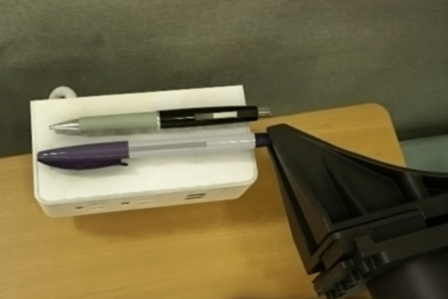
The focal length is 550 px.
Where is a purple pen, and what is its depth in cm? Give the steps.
Pixel: (50, 157)
Edge pixels: (39, 162), (268, 136)
Apparent size = sqrt((268 - 39)^2 + (162 - 136)^2) = 230 px
Real size: about 13.8 cm
Distance = focal length * real size / apparent size = 550 * 13.8 / 230 = 33.0 cm
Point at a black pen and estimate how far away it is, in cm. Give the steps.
Pixel: (210, 115)
Edge pixels: (48, 127), (271, 112)
Apparent size = sqrt((271 - 48)^2 + (127 - 112)^2) = 224 px
Real size: about 14.1 cm
Distance = focal length * real size / apparent size = 550 * 14.1 / 224 = 34.6 cm
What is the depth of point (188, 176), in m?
0.344
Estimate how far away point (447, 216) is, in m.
0.295
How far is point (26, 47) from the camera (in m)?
0.456
